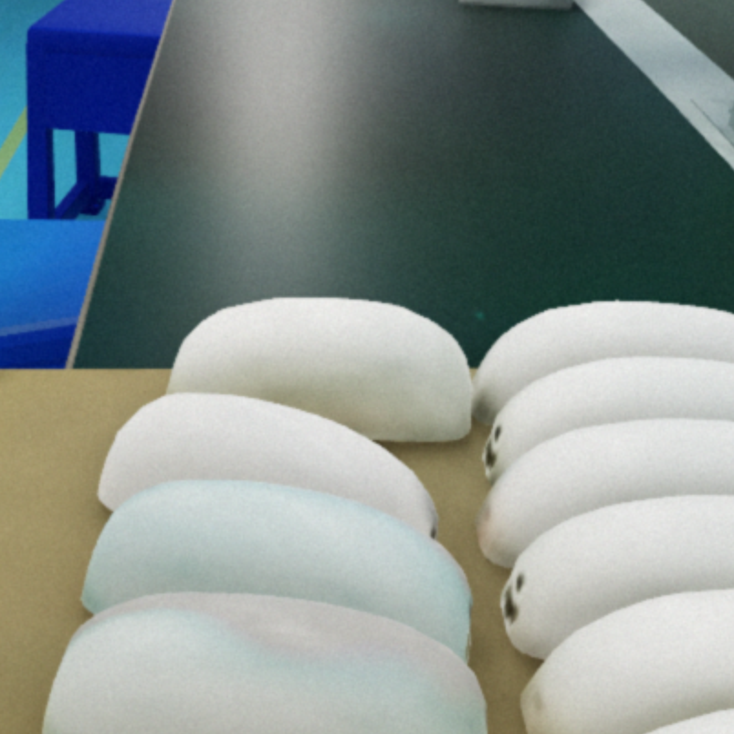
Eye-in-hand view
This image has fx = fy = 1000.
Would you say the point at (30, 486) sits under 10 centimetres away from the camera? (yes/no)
No
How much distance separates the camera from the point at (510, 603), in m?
Estimated at 0.246 metres.
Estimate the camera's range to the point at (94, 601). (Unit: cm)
Around 23.3 centimetres.
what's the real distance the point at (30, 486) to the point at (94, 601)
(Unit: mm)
It's about 58 millimetres.
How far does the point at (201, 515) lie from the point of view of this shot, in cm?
Roughly 21.9 centimetres.
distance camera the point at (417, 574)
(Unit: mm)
About 216 millimetres.
